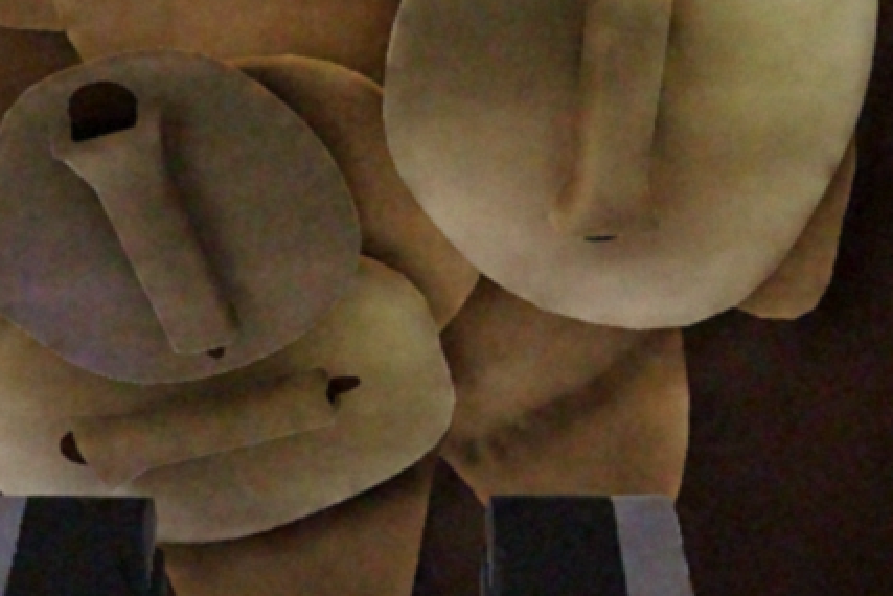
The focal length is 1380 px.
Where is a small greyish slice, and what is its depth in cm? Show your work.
Location: (170, 245)
Endpoints: (4, 115), (315, 323)
Apparent size = sqrt((315 - 4)**2 + (323 - 115)**2) = 374 px
True size ~ 5.4 cm
Depth = focal length * true size / apparent size = 1380 * 5.4 / 374 = 19.9 cm
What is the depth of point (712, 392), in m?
0.222
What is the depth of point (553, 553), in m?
0.105
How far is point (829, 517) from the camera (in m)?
0.199
